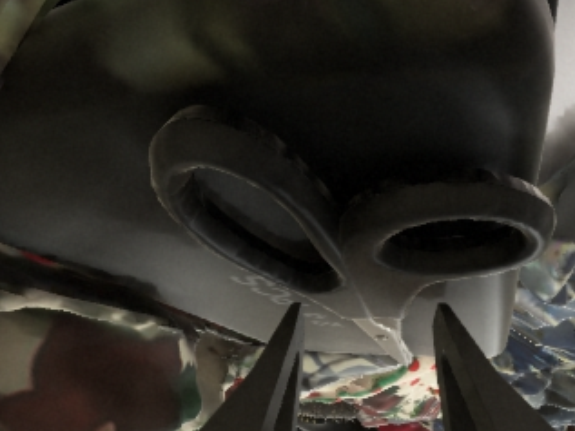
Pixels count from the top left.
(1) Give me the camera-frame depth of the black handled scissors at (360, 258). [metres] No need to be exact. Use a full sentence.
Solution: In camera coordinates, the black handled scissors at (360, 258) have a depth of 0.08 m.
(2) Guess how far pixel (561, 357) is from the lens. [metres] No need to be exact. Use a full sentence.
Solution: The scene depth at pixel (561, 357) is 0.24 m.
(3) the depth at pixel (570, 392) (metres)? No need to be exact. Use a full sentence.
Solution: Pixel (570, 392) lies at roughly 0.30 m from the camera.
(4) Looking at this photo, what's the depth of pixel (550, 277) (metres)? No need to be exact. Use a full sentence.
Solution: From the look of it, pixel (550, 277) is 0.13 m from the camera.
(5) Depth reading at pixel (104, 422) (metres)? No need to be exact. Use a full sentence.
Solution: Pixel (104, 422) appears at a camera distance of 0.15 m.
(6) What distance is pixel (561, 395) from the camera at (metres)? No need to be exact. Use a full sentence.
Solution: Measured from the camera, pixel (561, 395) is 0.30 m away.
